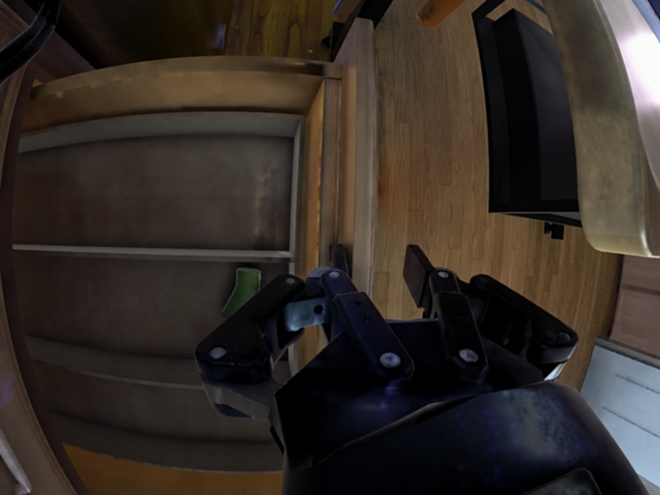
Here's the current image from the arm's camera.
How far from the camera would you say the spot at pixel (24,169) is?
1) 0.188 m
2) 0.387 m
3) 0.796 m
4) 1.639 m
1)

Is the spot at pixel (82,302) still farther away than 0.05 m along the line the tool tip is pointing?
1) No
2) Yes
1)

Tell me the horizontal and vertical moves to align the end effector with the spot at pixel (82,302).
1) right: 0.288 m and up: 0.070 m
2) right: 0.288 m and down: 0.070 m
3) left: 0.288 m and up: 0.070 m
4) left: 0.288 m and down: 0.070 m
4)

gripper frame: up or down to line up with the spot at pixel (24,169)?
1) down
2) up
2)

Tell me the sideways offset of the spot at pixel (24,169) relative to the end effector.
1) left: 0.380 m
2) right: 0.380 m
1)

